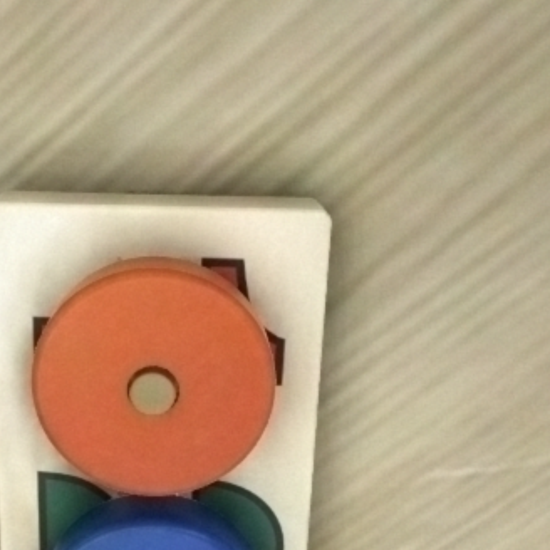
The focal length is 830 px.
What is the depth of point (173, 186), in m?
0.138
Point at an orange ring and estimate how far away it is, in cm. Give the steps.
Pixel: (106, 351)
Opposite edges: (32, 376), (274, 376)
Size in pixels = 274 - 32 = 242 px
Actual size ≈ 3.6 cm
Distance = focal length * actual size / size in pixels = 830 * 3.6 / 242 = 12.3 cm
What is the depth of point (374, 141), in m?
0.136
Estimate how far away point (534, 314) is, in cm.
14.5
